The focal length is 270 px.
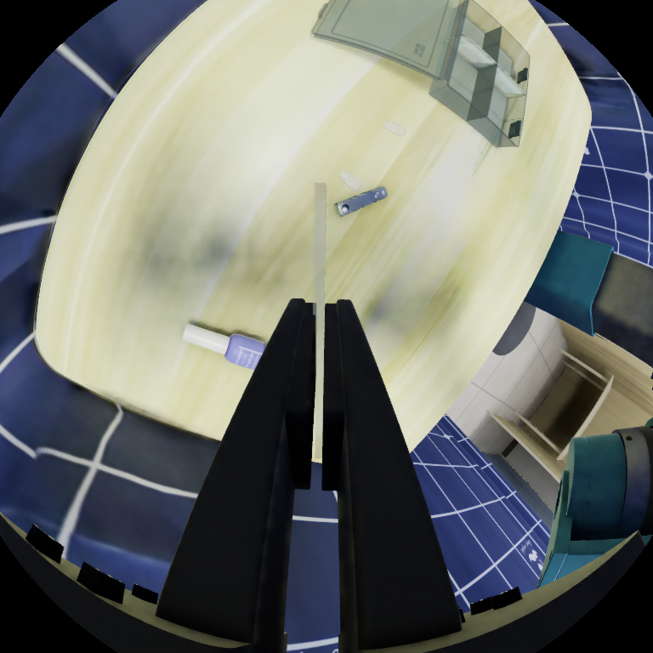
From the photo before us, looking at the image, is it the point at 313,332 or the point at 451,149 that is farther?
the point at 451,149

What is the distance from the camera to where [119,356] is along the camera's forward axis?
220 mm

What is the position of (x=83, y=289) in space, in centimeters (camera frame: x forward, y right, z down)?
(18.2, -23.6, -3.6)

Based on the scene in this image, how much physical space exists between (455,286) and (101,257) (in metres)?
0.395

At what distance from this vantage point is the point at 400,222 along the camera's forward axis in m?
0.255

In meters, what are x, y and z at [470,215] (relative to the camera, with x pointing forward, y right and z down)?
(0.276, 0.177, -0.136)

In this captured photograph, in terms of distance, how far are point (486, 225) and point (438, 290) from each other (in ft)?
0.378

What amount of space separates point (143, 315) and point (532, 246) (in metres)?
0.541

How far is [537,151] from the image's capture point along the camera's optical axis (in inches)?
10.36

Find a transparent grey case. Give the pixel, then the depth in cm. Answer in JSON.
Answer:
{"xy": [462, 73], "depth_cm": 18.9}

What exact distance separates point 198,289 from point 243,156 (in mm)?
125

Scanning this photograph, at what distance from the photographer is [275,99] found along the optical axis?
171 mm

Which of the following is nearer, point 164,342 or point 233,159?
point 233,159

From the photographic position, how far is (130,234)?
0.597ft

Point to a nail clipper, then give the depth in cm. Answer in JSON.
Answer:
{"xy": [359, 204], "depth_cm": 22.6}

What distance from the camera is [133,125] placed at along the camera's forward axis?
0.140 metres

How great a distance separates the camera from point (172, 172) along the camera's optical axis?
17.3 centimetres

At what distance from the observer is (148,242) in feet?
0.627

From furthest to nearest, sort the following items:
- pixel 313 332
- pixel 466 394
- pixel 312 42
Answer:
pixel 466 394, pixel 312 42, pixel 313 332
